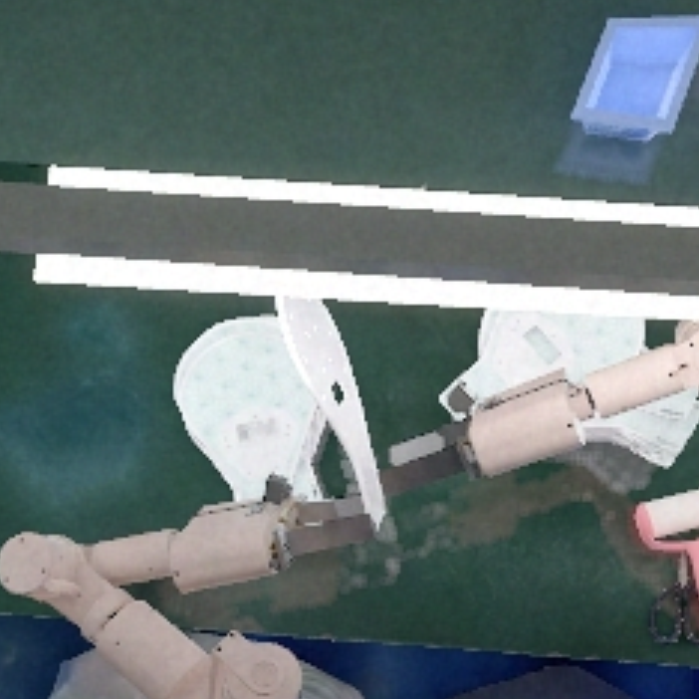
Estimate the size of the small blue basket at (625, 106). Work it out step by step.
Physical size ≈ 16.6 cm
Edges: (617, 136), (660, 18)
Size in pixels = √((660 − 617)² + (136 − 18)²) = 126 px
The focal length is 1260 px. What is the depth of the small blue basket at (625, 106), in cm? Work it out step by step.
Depth = focal length × physical size / size in pixels = 1260 × 16.6 / 126 = 166.0 cm
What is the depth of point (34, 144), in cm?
176.6
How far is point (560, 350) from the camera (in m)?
1.51
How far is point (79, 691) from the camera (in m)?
2.11
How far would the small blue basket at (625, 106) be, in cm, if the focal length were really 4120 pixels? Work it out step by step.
Depth = focal length × physical size / size in pixels = 4120 × 16.6 / 126 = 542.8 cm
